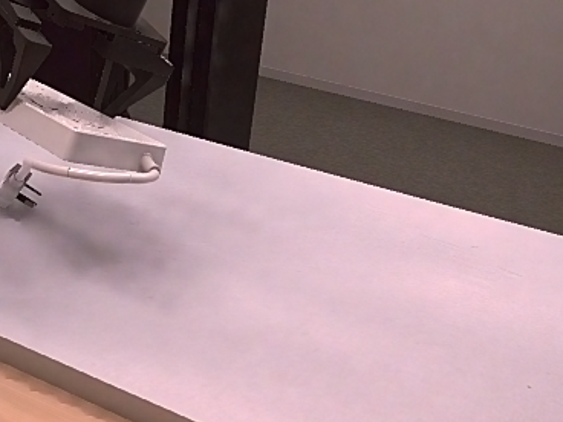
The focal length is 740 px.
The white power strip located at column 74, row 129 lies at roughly 52.5cm from the camera.
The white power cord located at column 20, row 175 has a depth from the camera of 63.6cm.
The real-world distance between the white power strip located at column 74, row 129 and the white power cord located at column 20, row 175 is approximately 13.7cm.
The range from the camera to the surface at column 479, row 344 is 57.6cm.
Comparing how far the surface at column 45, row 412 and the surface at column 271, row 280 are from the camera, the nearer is the surface at column 45, row 412.
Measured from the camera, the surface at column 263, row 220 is 74.8cm away.
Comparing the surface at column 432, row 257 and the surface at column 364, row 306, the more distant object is the surface at column 432, row 257.
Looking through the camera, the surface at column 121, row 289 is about 58.1cm away.
